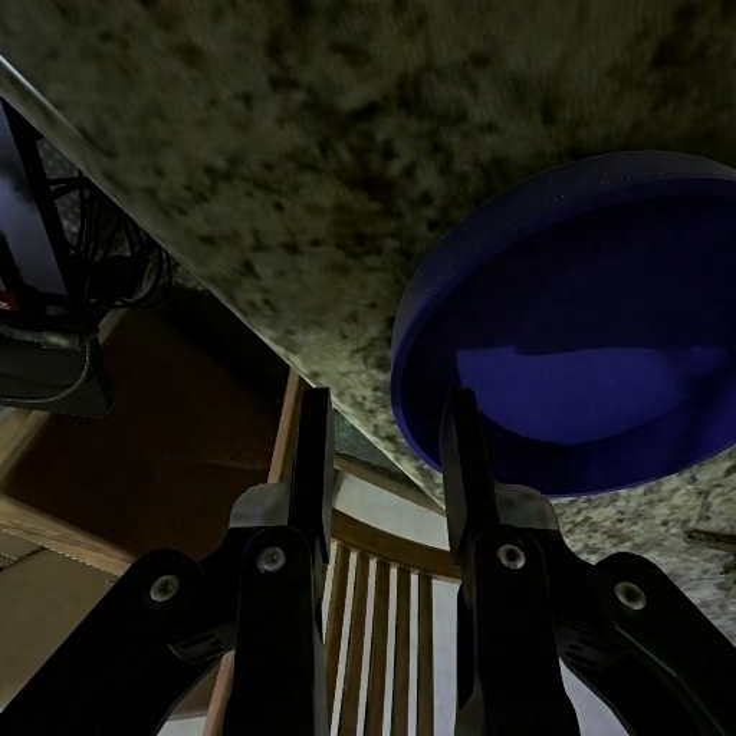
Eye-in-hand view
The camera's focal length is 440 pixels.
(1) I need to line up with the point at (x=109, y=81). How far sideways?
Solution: Left 61 mm.
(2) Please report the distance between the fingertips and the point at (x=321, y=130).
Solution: 71 mm.
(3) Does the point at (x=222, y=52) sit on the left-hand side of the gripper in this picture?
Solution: Yep.
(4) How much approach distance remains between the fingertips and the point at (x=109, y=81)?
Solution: 34 mm.
